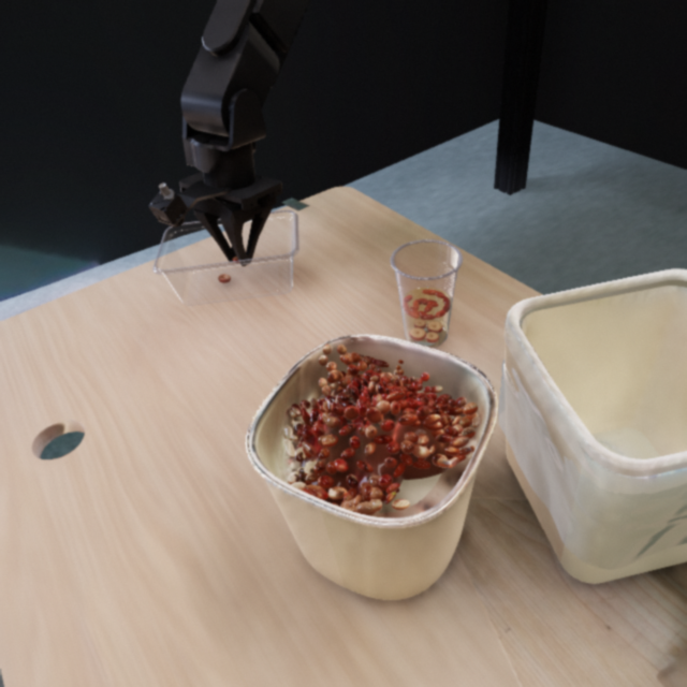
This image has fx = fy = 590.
[request] How far into the scene is the cream square bin at (595, 457), counting from the camera?
a: 13 in b: 18 in c: 27 in d: 9 in
[reply] a
[request] If I'm looking through this camera, how far away is the surface at (393, 461)?
a: 3 in b: 6 in c: 14 in
[reply] c
[request] Which of the clear plastic cup at (429, 303) and the surface at (406, 347) is at the front, depth-wise?
a: the clear plastic cup at (429, 303) b: the surface at (406, 347)
[reply] b
[request] Say the depth of the surface at (628, 427).
a: 4 in b: 20 in c: 42 in d: 9 in
[reply] b
[request] Give me the depth of the surface at (262, 222).
a: 16 in b: 10 in c: 27 in
[reply] c
[request] I need the actual distance from the cream square bin at (595, 457) to the clear plastic cup at (429, 303), not the on-screen one.
a: 11 in b: 7 in
[reply] a
